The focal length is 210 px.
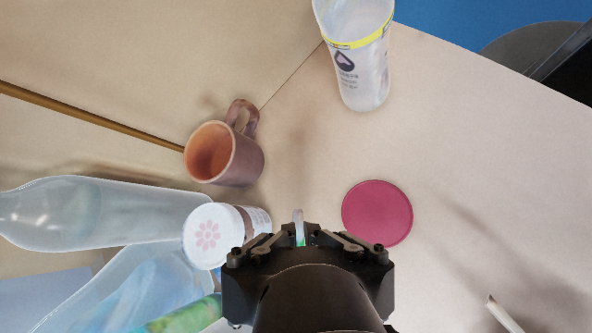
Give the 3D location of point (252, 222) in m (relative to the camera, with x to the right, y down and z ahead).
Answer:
(-0.058, 0.076, 0.291)

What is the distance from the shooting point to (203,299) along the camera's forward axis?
320 millimetres

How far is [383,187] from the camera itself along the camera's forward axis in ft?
0.978

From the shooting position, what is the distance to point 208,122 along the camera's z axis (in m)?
0.326

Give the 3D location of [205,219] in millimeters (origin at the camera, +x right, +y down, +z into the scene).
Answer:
(-114, 67, 271)

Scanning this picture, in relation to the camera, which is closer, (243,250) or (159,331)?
(243,250)

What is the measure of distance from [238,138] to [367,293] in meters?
0.266

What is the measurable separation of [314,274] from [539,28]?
1.079 meters

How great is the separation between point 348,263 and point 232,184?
25.8 centimetres

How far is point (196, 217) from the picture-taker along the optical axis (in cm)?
27.6

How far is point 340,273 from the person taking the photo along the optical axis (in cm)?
8.6

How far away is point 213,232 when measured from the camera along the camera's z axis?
0.864 feet

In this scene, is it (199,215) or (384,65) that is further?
(199,215)

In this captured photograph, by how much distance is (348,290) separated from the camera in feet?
0.242

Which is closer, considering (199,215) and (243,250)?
(243,250)

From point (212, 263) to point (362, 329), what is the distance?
239 millimetres

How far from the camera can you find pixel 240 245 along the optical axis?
0.848ft
